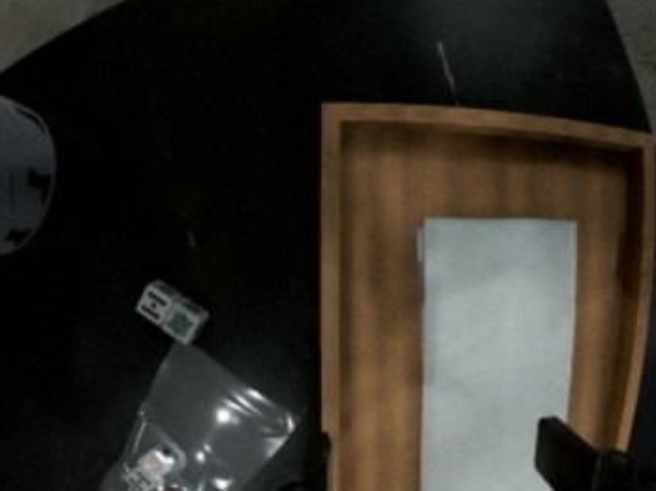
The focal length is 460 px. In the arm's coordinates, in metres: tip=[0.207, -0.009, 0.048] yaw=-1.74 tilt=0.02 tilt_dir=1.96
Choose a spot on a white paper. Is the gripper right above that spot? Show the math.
White paper: at (482, 347)
Spot straight below the gripper: (410, 384)
Error right in the picture ≈ 0.035 m
Error up in the picture ≈ 0.019 m
Picture right, in the arm's axes = (cos(yaw), sin(yaw)) = (cos(-1.74), sin(-1.74)) = (-0.168, -0.986)
Picture up, in the arm's axes = (-sin(yaw), cos(yaw)) = (0.986, -0.168)
Move = error right × picture right + error up × picture up = 0.035 × (-0.168, -0.986) + 0.019 × (0.986, -0.168) = (0.013, -0.038) m
Goal = tip + move = (0.207, -0.009) + (0.013, -0.038) = (0.220, -0.047) m
Length of the move = √(0.013² + (-0.038)²) = 0.040 m
Lined up (within 0.02 m)? 0.040 ≥ 0.02, so no
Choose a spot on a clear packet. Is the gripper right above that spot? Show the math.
Clear packet: at (188, 411)
Spot straight below the gripper: (410, 384)
Error right in the picture ≈ -0.115 m
Error up in the picture ≈ -0.010 m
Picture right, in the arm's axes = (cos(yaw), sin(yaw)) = (cos(-1.74), sin(-1.74)) = (-0.168, -0.986)
Picture up, in the arm's axes = (-sin(yaw), cos(yaw)) = (0.986, -0.168)
Move = error right × picture right + error up × picture up = -0.115 × (-0.168, -0.986) + (-0.010) × (0.986, -0.168) = (0.009, 0.115) m
Goal = tip + move = (0.207, -0.009) + (0.009, 0.115) = (0.216, 0.106) m
Length of the move = √(0.009² + 0.115²) = 0.115 m
Lined up (within 0.02 m)? 0.115 ≥ 0.02, so no
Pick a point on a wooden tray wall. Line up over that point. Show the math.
Wooden tray wall: at (557, 132)
Spot straight below the gripper: (410, 384)
Error right in the picture ≈ 0.071 m
Error up in the picture ≈ 0.124 m
Picture right, in the arm's axes = (cos(yaw), sin(yaw)) = (cos(-1.74), sin(-1.74)) = (-0.168, -0.986)
Picture up, in the arm's axes = (-sin(yaw), cos(yaw)) = (0.986, -0.168)
Move = error right × picture right + error up × picture up = 0.071 × (-0.168, -0.986) + 0.124 × (0.986, -0.168) = (0.110, -0.091) m
Goal = tip + move = (0.207, -0.009) + (0.110, -0.091) = (0.317, -0.100) m
Length of the move = √(0.110² + (-0.091)²) = 0.143 m
Lined up already (within 0.02 m)? 0.143 ≥ 0.02, so no
